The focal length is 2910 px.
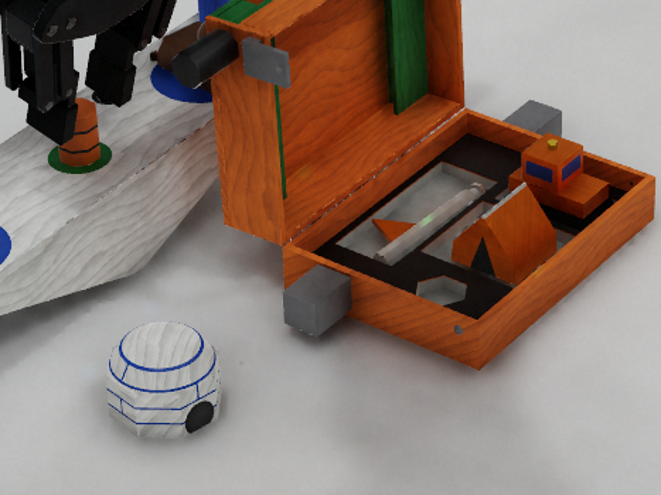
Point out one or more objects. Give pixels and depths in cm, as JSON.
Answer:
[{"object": "tent", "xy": [515, 239], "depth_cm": 107.1}, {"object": "igloo", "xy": [162, 402], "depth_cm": 100.1}]

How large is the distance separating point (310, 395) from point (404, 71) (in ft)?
0.53

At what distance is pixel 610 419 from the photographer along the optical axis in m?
1.01

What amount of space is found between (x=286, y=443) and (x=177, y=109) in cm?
16.3

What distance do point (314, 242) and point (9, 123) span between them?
0.555 ft

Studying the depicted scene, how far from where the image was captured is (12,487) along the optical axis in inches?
39.03

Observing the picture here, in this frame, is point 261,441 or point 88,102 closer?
point 261,441

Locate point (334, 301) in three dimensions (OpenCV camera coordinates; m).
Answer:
(0.002, 0.020, 1.050)

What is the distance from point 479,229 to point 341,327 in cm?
6.2

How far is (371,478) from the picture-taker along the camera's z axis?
0.99 metres

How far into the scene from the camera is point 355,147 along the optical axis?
3.671 ft

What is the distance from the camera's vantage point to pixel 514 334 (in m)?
1.05

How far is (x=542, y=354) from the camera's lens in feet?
3.43

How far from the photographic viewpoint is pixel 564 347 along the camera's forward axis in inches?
41.25

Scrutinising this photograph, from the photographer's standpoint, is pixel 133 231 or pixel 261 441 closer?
pixel 261 441

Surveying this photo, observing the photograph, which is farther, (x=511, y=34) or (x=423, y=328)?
(x=511, y=34)

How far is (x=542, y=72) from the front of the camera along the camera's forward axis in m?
1.21

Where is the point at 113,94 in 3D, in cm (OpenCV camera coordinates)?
(-8.0, -5.7, 107.5)
